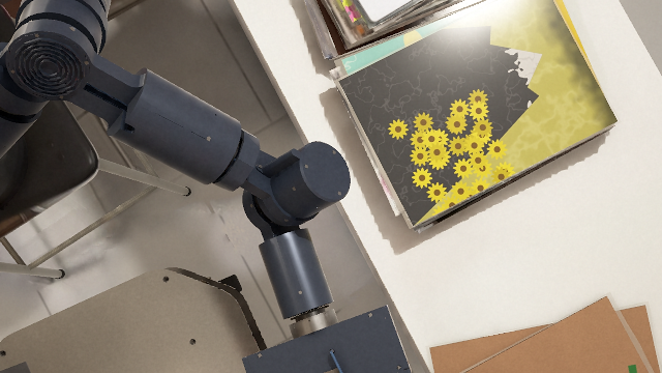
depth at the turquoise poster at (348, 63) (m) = 1.012
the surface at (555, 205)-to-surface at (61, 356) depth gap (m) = 0.584
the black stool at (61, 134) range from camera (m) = 1.378
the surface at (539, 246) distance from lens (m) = 1.061
